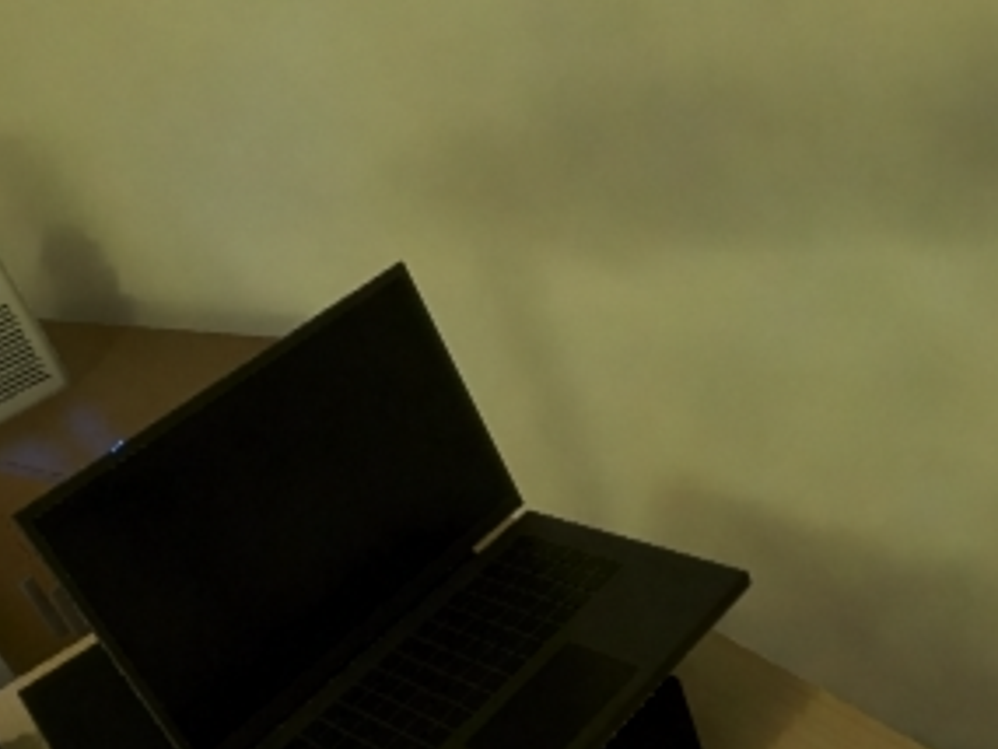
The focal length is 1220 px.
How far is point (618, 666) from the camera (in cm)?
82.4
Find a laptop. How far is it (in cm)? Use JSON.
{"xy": [330, 477], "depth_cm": 89.5}
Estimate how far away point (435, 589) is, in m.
0.961
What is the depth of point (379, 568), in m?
0.927
